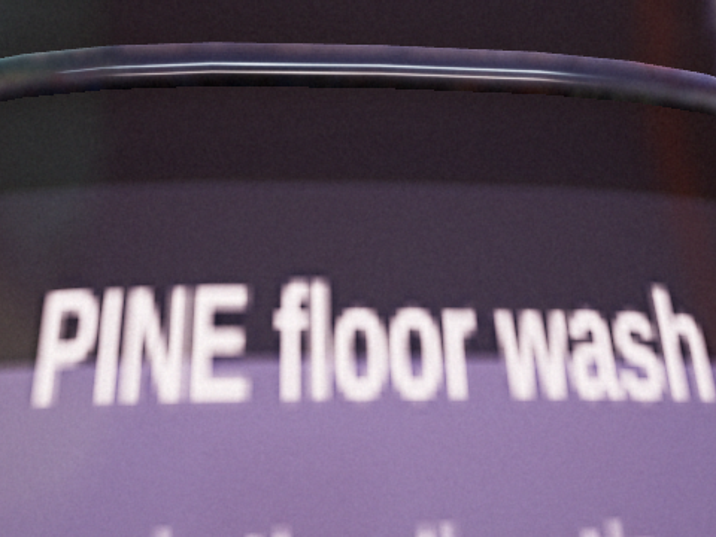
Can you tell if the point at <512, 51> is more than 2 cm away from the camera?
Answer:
Yes
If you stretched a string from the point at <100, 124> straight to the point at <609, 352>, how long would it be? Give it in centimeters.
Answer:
3.0 cm
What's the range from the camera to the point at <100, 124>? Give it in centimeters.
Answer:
4.4 cm
